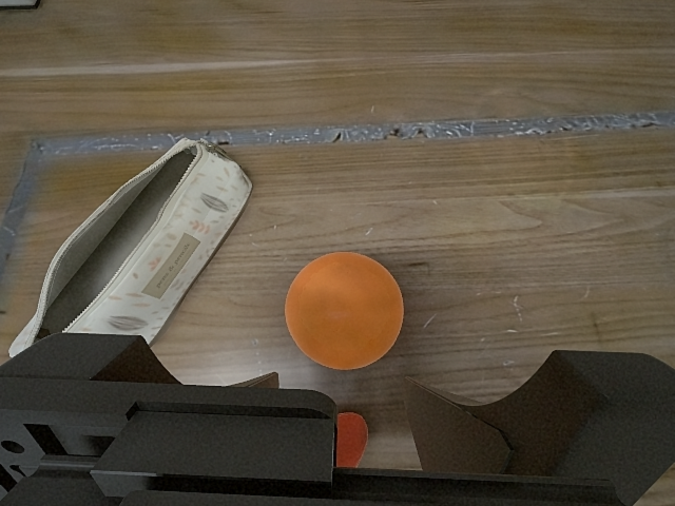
Input: Where does the white pencil case at (138, 288) sit laterally compared with the fingertips (cm)?
Output: 14.2 to the left
Input: Lateral shift needed to align the end effector with the spot at pixel (634, 209) (cm)?
Output: 25.9 to the right
Input: Does the spot at pixel (525, 82) sit on the left-hand side of the gripper in this picture?
Output: no
Input: Could you tell me how far to the left or right the spot at pixel (261, 259) is from the fingers (cm)?
Output: 7.0 to the left
Input: if the hand moves 2 centimetres straight ahead, does it still fall short of the white pencil case at (138, 288)
Output: yes
Input: What's the remaining forward stroke to the spot at pixel (634, 209) (cm)? Leave out the unit.
Output: 12.4
